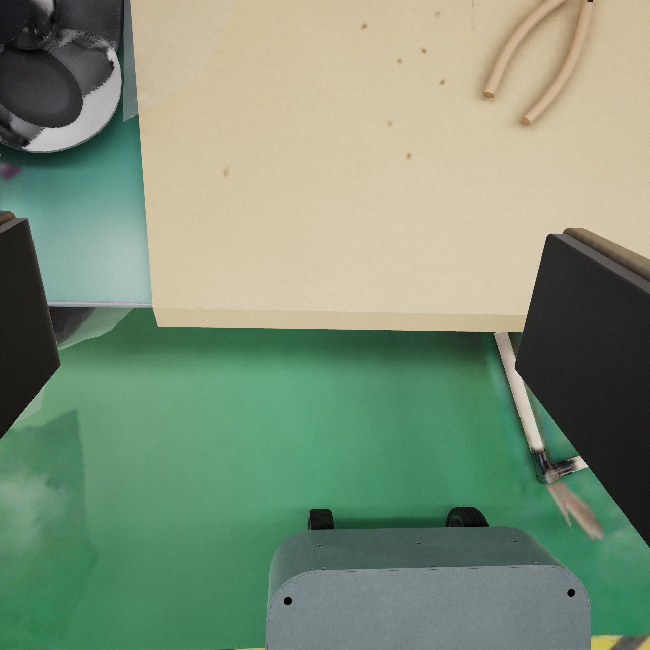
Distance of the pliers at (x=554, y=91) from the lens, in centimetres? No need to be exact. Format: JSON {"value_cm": 30}
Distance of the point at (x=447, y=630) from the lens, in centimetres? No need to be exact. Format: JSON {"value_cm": 74}
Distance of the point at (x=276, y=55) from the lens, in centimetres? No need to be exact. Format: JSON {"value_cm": 30}
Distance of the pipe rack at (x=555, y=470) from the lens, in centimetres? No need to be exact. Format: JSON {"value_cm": 109}
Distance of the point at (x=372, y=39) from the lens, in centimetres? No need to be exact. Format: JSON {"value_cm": 30}
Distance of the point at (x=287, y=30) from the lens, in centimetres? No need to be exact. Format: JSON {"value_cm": 30}
